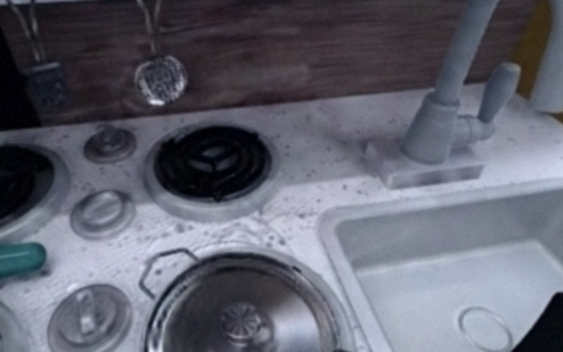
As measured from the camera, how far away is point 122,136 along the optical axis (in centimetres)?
37.7

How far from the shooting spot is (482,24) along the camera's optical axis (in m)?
0.296

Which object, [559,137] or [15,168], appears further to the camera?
[559,137]

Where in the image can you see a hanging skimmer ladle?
(178,69)

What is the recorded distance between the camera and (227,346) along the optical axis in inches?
7.72

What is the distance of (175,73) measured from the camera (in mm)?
343

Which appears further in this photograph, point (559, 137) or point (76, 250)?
point (559, 137)

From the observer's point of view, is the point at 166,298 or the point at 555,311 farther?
the point at 166,298

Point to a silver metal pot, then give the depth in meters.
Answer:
(335,338), 0.208 meters

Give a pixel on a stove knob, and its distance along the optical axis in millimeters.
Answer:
(93, 314), 234 millimeters

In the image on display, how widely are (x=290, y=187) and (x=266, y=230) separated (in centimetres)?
5.6

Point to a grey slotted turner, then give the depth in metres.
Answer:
[45, 68], 0.315 metres

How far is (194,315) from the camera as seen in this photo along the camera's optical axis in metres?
0.207

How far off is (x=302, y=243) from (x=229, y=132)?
0.138 metres

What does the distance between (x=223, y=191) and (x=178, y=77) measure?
11.7 centimetres

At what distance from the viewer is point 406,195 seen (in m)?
0.365

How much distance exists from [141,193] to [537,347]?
32.0cm

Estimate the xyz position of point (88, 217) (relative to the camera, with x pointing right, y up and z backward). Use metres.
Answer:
(-0.157, -0.034, -0.294)

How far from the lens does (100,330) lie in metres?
0.233

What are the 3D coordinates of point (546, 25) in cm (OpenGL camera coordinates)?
(29.5, 17.1, -46.9)

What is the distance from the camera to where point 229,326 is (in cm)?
19.1
